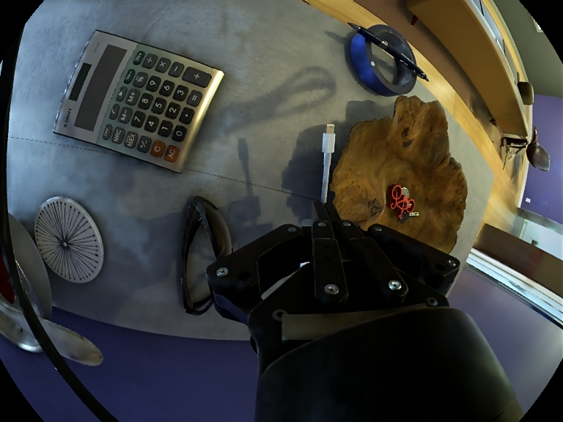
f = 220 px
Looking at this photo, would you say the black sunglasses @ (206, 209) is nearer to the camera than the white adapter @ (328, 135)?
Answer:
nope
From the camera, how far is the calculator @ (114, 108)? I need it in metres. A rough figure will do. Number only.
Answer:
0.14
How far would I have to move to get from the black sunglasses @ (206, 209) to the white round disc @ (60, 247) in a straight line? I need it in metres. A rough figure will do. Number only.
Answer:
0.19
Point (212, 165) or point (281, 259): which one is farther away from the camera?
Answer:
point (212, 165)
